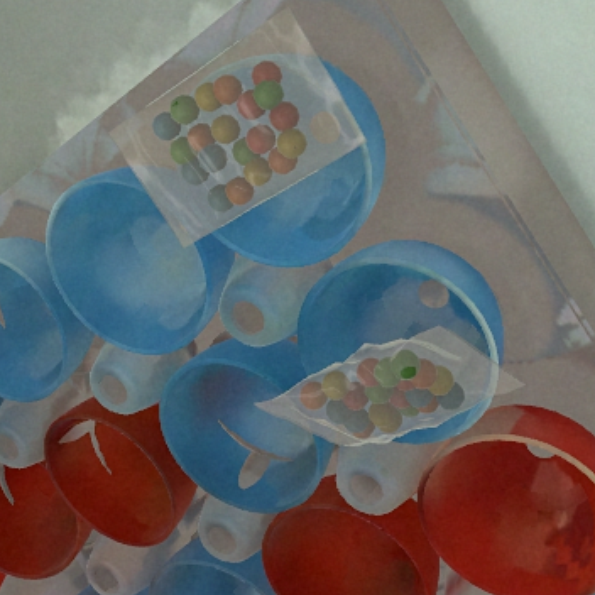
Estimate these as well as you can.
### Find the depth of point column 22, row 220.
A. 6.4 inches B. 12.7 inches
A

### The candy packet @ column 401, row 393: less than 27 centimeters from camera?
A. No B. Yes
B

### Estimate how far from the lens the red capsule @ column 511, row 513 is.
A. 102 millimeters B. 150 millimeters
B

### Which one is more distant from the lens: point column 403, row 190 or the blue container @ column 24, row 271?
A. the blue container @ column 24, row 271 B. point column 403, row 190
A

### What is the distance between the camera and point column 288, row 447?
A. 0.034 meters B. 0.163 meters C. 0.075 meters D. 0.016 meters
B

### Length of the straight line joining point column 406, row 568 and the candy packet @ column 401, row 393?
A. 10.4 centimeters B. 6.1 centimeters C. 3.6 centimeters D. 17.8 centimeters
B

